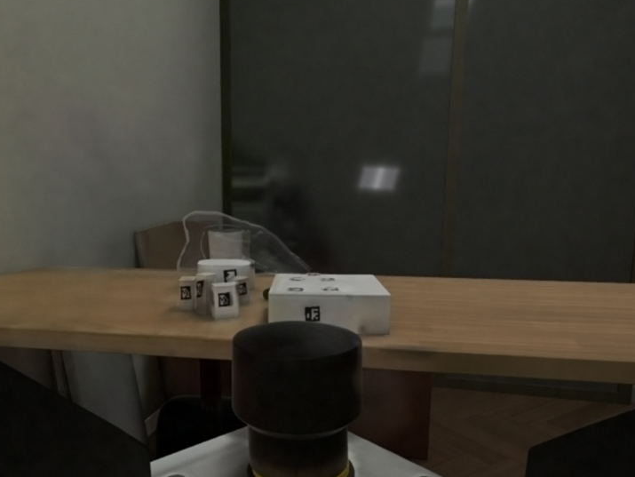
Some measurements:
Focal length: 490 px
**Question:** What's the 3D distance the white printed block at (230, 291) to the spot at (535, 286)?
(A) 25.8 inches
(B) 14.7 inches
**Answer:** A

**Question:** farther from camera: the spot at (480, 433) or the white printed block at (230, 291)?
(A) the spot at (480, 433)
(B) the white printed block at (230, 291)
**Answer:** A

**Question:** What depth would a depth sensor at the camera report for the spot at (57, 133)?
(A) 88.4 inches
(B) 49.3 inches
**Answer:** B

**Question:** What is the depth value of the spot at (582, 284)?
(A) 25.9 inches
(B) 41.7 inches
**Answer:** B

**Question:** Let me know the depth of the spot at (535, 286).
(A) 40.6 inches
(B) 28.2 inches
(C) 58.4 inches
**Answer:** A

**Question:** Guess how far the spot at (315, 319) is from the lens.
(A) 45.5 inches
(B) 25.5 inches
**Answer:** B

**Question:** The spot at (498, 293) — depth?
(A) 21.5 inches
(B) 37.4 inches
(C) 65.0 inches
**Answer:** B

